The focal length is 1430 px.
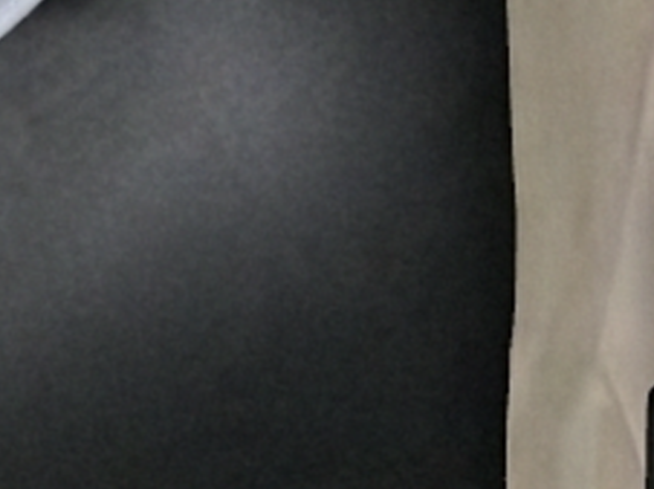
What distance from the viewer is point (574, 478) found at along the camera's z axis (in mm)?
246

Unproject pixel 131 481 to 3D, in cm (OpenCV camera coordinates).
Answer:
(-4.1, 5.1, 30.9)

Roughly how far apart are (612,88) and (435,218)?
7.9cm

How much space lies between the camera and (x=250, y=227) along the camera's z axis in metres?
0.291

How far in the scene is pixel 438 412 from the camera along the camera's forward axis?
0.980ft

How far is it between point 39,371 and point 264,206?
0.196ft

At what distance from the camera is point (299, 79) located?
0.926ft

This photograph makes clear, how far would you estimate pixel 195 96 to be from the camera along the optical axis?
28.5 cm

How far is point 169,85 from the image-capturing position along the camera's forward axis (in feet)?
0.935

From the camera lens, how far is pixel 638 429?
20.8cm

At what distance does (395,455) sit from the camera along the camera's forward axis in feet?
0.992

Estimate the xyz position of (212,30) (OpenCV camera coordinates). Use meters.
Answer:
(-0.022, -0.041, 0.281)

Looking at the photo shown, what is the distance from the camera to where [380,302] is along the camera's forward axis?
29.3 centimetres

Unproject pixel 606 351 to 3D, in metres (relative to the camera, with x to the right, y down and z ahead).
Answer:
(0.044, 0.017, 0.224)
